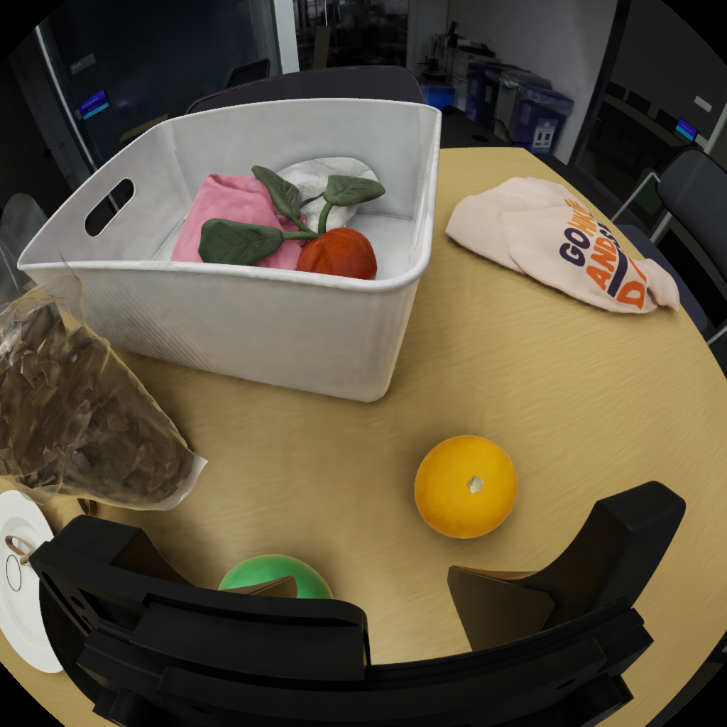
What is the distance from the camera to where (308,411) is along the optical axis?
0.280 meters

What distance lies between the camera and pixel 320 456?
0.261 m

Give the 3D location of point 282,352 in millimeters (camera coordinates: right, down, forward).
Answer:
(-56, -8, 218)

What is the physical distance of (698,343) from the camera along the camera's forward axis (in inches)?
12.30

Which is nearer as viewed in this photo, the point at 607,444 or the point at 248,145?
the point at 607,444

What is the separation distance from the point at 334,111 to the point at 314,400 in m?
0.319

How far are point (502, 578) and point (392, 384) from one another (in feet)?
0.713

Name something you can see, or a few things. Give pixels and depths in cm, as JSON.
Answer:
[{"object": "red plush radish", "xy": [337, 247], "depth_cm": 26.6}, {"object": "orange fruit", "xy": [460, 495], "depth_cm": 18.8}, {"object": "pale pink shirt", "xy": [549, 238], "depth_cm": 33.3}]

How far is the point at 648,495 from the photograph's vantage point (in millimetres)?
41

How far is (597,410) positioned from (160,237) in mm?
597

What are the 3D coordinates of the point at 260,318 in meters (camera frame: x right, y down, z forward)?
(-0.060, -0.026, 0.181)

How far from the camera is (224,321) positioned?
0.636ft

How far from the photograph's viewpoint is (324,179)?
1.157ft

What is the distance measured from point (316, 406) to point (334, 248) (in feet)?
0.456

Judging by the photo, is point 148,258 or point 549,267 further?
point 148,258

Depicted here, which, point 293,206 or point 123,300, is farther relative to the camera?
point 293,206

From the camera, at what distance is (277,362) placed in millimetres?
236

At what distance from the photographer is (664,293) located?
310mm
